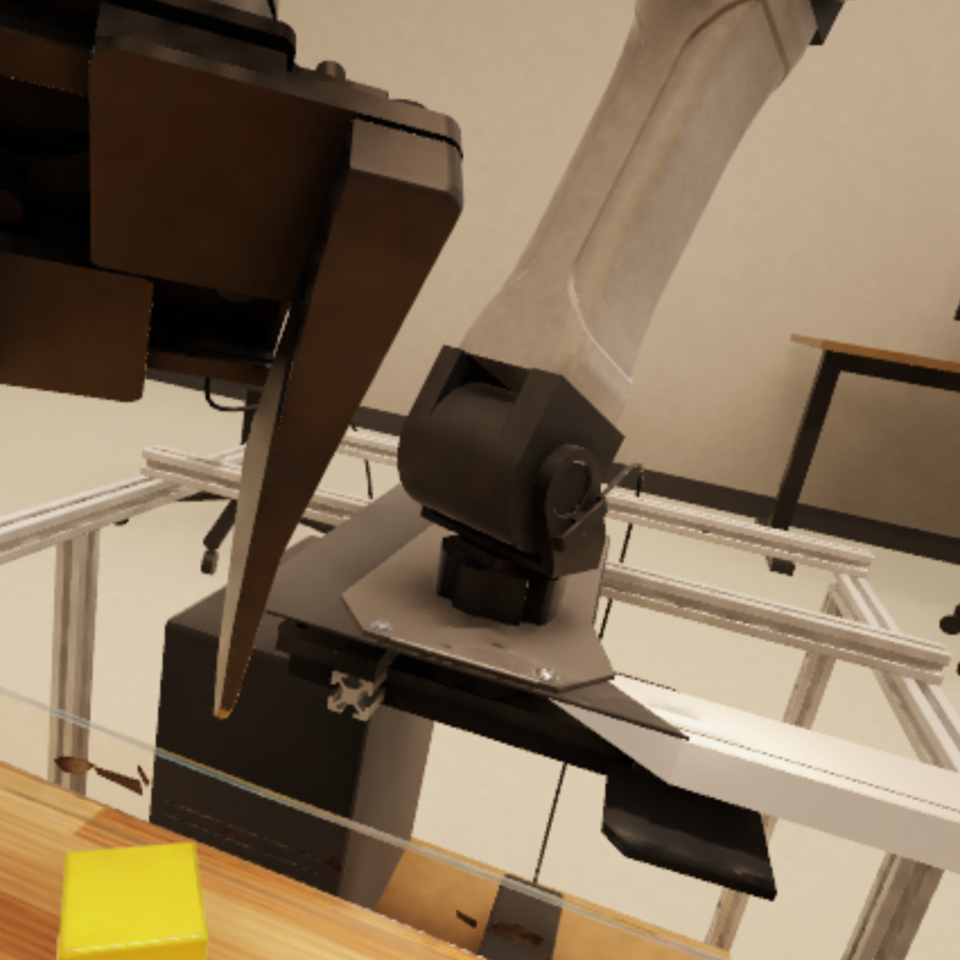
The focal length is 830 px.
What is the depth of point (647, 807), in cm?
33.5
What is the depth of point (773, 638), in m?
0.499
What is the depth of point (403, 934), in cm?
25.5
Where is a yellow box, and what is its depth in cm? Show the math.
Location: (102, 954)
Edges: (58, 952), (207, 952)
Size in the image = 207 - 58 = 149 px
True size ≈ 2.9 cm
Distance from the camera = focal length × true size / size in the image = 830 × 2.9 / 149 = 16.2 cm
